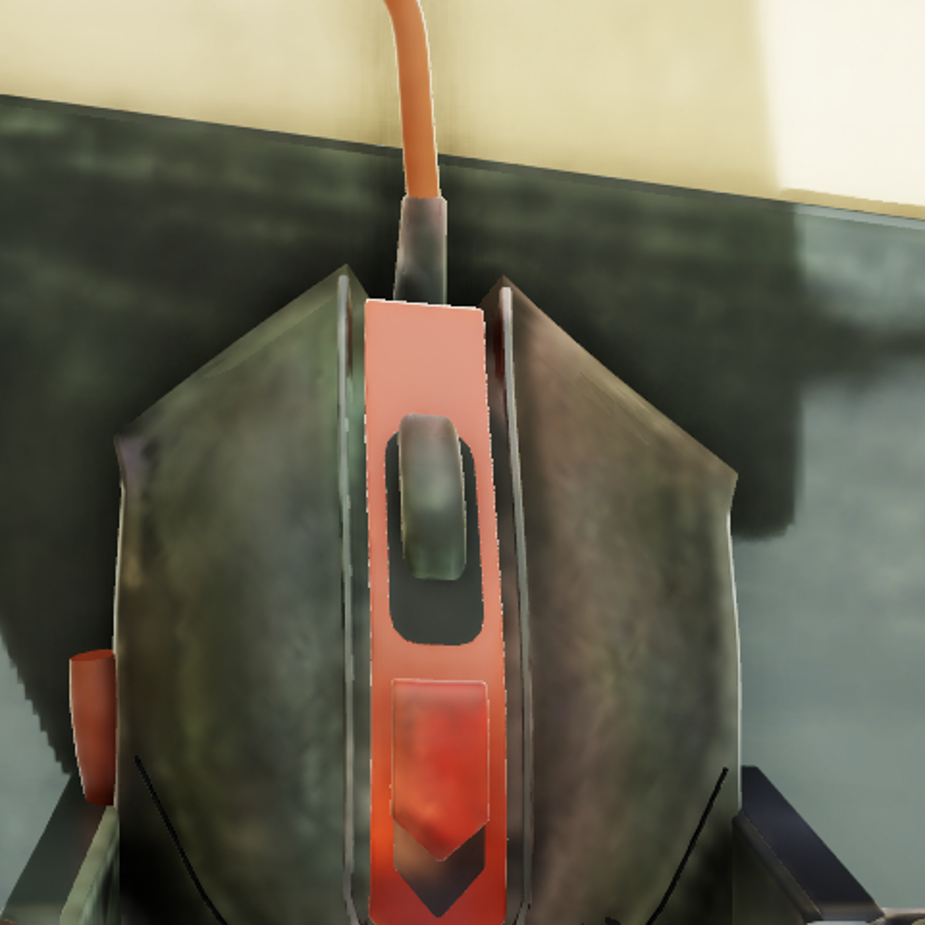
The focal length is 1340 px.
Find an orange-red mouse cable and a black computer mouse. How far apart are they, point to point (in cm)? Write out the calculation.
Orange-red mouse cable: pixel (415, 89), depth ≈ 13.8 cm
Black computer mouse: pixel (378, 582), depth ≈ 12.3 cm
Offset across the image ≈ 4.9 cm
Depth offset = 13.8 - 12.3 = 1.5 cm
Distance = sqrt(offset across the image^2 + depth offset^2) = sqrt(4.9^2 + 1.5^2) = 5.1 cm
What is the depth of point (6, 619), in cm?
16.2
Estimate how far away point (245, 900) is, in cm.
12.3
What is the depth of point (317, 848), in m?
0.12
